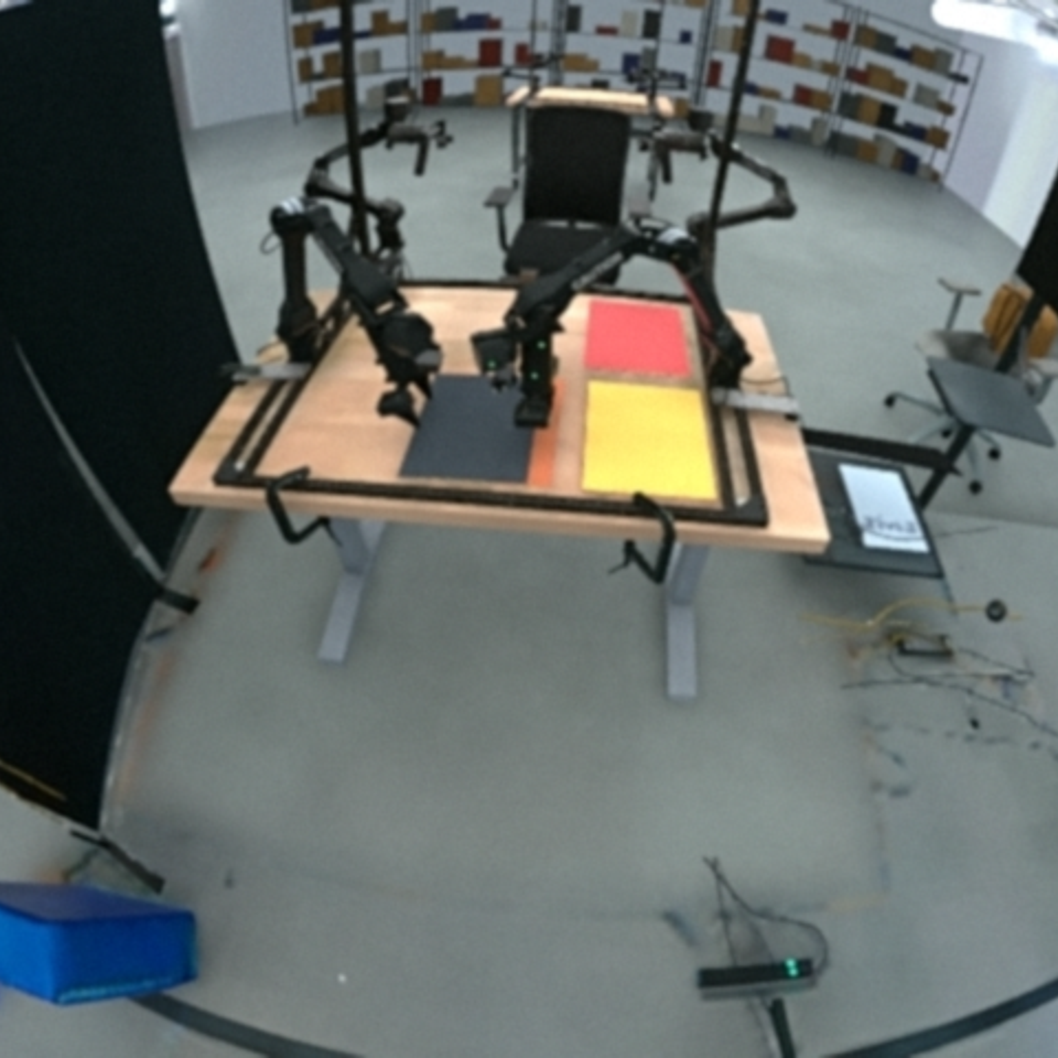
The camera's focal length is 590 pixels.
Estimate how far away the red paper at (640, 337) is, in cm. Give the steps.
Real span ≈ 22.8 cm
Opposite edges: (586, 332), (685, 342)
Span in the image = √((685 - 586)² + (342 - 332)²) = 100 px
Distance from the camera = focal length · real span / span in the image = 590 · 22.8 / 100 = 134.5 cm
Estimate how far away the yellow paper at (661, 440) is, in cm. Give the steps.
Real span ≈ 22.6 cm
Opposite edges: (586, 435), (707, 444)
Span in the image = √((707 - 586)² + (444 - 435)²) = 121 px
Distance from the camera = focal length · real span / span in the image = 590 · 22.6 / 121 = 110.2 cm
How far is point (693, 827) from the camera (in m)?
1.363
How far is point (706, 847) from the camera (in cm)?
133.0
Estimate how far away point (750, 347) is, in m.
1.327
